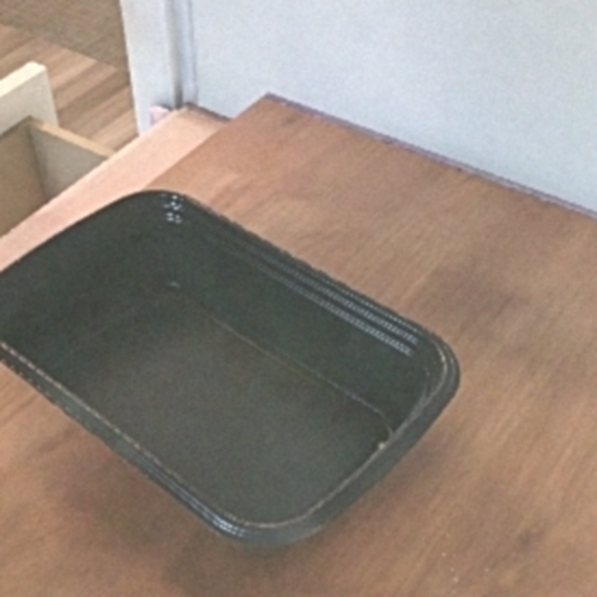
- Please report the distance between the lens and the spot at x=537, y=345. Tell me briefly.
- 47.5cm from the camera.
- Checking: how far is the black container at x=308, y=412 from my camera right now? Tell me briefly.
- Somewhere near 43.3cm.
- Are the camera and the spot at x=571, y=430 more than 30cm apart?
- Yes
